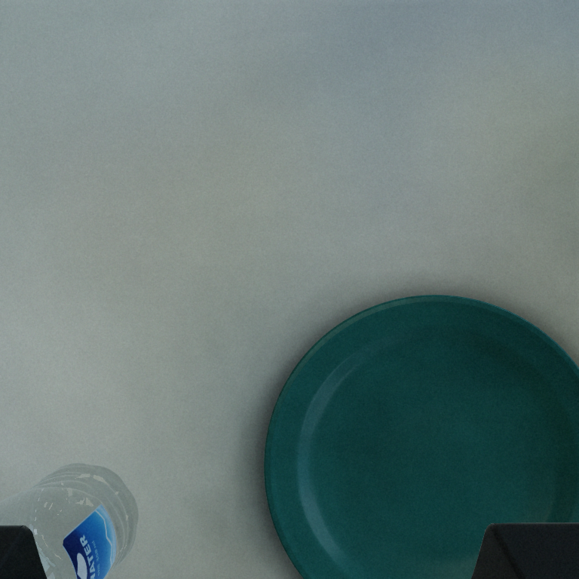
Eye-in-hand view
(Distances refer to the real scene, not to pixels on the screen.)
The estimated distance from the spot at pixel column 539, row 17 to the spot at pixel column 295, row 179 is 15.6cm.
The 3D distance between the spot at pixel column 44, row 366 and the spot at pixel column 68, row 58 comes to 16.9cm.
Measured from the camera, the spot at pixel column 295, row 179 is 31.3cm away.
